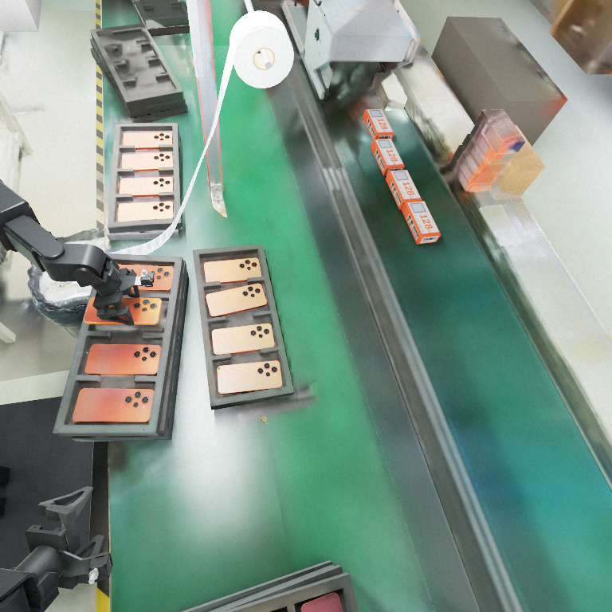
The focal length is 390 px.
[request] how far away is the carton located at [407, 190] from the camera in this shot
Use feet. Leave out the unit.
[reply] 4.9
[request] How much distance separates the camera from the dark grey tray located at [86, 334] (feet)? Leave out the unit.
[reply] 3.2
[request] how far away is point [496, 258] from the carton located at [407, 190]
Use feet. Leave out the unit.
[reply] 1.4
